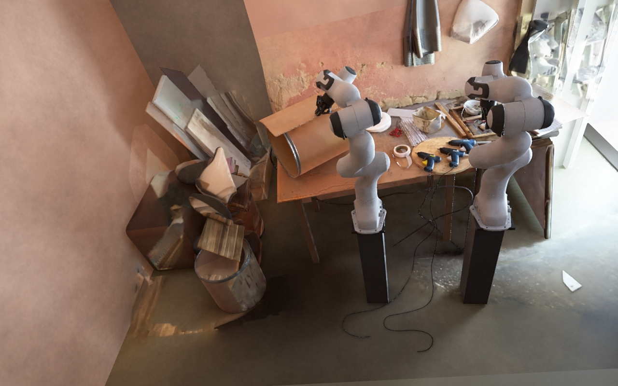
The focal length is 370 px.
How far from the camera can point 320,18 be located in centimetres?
233.8

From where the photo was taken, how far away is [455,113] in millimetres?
2505

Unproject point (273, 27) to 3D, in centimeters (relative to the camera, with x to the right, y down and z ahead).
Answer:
(-23.1, -106.6, 236.0)

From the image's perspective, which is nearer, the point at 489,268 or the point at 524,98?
the point at 524,98

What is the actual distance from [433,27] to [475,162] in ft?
3.811

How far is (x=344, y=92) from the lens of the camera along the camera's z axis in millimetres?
1504

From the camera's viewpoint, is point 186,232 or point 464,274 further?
point 186,232

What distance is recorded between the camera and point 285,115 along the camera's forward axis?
84.78 inches

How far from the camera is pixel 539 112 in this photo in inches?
51.04

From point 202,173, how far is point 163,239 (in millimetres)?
574

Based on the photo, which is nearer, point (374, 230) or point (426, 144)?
point (374, 230)

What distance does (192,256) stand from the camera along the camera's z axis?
2889mm

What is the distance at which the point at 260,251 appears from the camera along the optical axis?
115.84 inches

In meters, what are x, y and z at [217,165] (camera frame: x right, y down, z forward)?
(-0.690, -0.206, 2.768)

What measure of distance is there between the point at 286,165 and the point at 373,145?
3.249 ft

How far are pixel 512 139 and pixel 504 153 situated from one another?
0.075 metres

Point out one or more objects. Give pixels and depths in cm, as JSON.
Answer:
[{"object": "grey textured sheets", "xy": [421, 51], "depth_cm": 238.8}, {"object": "white bag", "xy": [474, 12], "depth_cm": 229.4}, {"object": "brown slatted panel", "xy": [231, 245], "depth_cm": 241.0}, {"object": "pale beige scrap", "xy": [208, 179], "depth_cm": 270.1}, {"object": "blue glue gun", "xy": [453, 153], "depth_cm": 217.9}]

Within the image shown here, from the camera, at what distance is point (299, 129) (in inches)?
83.41
